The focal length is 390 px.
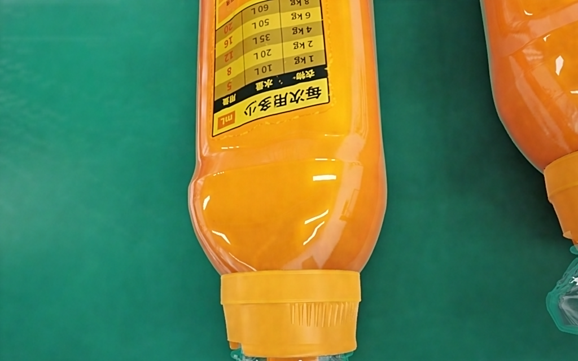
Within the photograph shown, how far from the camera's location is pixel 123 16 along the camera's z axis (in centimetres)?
29.4

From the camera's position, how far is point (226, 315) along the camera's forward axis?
146mm

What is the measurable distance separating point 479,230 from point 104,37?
285mm

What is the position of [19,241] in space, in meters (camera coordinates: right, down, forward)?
(-0.181, 0.041, 0.262)

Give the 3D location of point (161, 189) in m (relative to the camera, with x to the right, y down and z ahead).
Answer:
(-0.077, 0.005, 0.236)

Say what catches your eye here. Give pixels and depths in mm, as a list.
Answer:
- orange bottle [309,236]: 129 mm

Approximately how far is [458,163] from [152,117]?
0.187 metres

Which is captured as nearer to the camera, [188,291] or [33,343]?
[188,291]

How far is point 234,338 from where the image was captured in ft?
0.457

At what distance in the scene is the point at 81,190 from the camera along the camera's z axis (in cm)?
25.7

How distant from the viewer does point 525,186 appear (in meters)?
0.172

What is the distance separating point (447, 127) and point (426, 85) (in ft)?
0.086

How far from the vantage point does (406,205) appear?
186mm

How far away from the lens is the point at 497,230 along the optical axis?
6.72 inches

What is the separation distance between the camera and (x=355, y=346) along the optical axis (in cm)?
14.4

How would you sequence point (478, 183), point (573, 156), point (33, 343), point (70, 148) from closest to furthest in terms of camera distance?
point (573, 156)
point (478, 183)
point (33, 343)
point (70, 148)

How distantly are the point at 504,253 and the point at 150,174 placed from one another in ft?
0.644

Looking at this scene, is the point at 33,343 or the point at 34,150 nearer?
the point at 33,343
